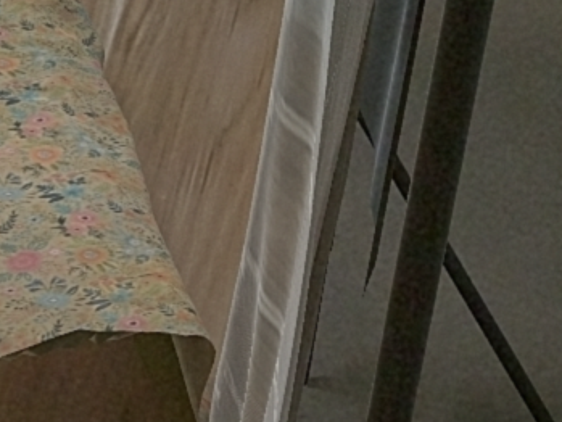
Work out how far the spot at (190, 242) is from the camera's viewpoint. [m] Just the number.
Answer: 2.48
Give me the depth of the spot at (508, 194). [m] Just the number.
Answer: 4.02
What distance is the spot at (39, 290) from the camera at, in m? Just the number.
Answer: 2.25
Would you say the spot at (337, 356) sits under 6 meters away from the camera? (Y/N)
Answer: Y.
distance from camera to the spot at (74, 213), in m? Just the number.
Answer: 2.32
